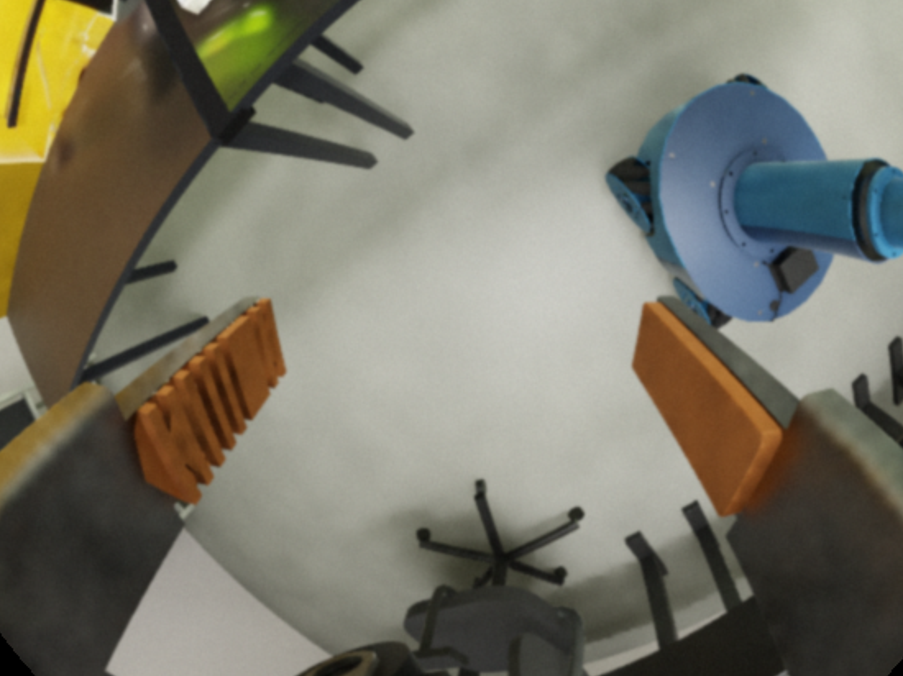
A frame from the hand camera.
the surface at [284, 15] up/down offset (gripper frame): up: 194 mm
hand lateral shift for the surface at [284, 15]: left: 200 mm
